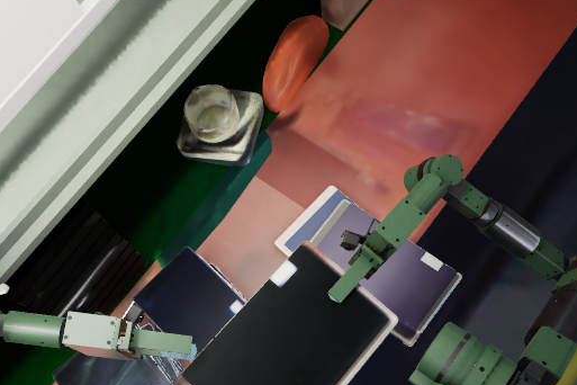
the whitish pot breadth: 0.17 m
